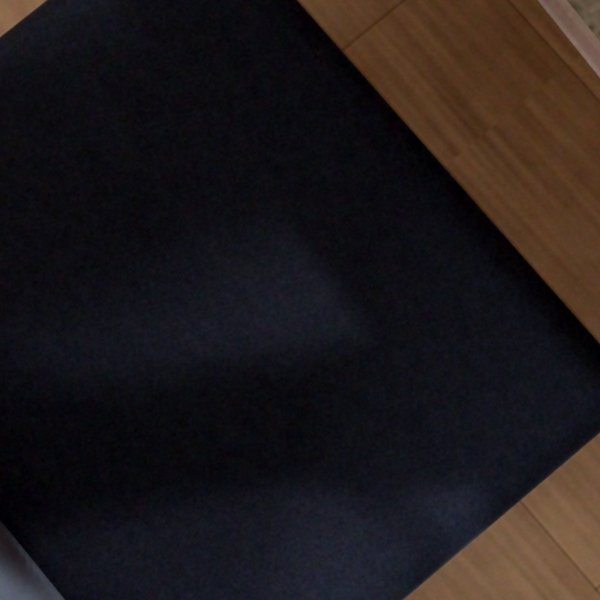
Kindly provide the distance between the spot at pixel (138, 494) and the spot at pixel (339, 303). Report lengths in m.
0.19
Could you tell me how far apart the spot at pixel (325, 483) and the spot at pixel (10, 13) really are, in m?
0.74
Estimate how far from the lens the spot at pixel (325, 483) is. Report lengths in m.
1.51
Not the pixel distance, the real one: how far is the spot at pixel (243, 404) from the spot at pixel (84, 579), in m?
0.16
